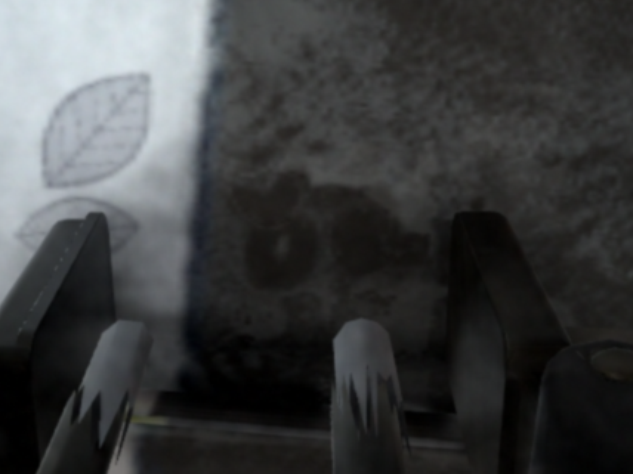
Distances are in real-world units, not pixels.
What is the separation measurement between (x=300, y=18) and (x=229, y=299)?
36mm

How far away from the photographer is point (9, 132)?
0.123 meters

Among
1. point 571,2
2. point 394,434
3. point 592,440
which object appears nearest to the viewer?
point 394,434

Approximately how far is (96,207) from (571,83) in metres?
0.060

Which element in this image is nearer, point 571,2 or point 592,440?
point 592,440

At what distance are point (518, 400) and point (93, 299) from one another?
50 millimetres

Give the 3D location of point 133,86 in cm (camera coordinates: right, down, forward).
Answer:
(-2.2, -1.8, 12.1)

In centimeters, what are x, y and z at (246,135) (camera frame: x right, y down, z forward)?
(-0.9, -1.2, 12.2)

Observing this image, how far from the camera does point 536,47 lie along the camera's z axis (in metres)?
0.119

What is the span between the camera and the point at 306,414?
0.124m

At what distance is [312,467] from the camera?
11.7 centimetres

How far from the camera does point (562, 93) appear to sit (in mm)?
120

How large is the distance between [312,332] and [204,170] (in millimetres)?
25

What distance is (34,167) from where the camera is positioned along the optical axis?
0.123 m

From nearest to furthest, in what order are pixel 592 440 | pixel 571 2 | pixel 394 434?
pixel 394 434 < pixel 592 440 < pixel 571 2

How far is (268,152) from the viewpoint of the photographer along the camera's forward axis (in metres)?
0.122

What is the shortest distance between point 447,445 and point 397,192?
0.031 metres

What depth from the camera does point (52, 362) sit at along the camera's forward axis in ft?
0.306

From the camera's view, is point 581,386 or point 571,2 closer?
point 581,386

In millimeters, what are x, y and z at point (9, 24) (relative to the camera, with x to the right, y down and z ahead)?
(-37, -26, 120)

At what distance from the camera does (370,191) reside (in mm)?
123
